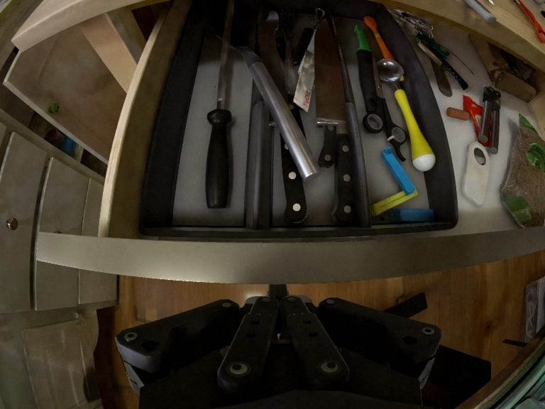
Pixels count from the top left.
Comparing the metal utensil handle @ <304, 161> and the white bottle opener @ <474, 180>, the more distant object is the white bottle opener.
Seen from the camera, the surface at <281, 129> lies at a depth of twenty-five centimetres.
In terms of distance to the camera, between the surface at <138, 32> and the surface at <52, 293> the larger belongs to the surface at <52, 293>.
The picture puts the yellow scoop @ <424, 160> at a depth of twenty-five centimetres.
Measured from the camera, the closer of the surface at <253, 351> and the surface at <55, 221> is the surface at <253, 351>.
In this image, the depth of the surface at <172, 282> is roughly ninety-two centimetres.
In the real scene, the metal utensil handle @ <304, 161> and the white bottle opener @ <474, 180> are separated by twenty-six centimetres, point to point.
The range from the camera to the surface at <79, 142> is fifty-seven centimetres.
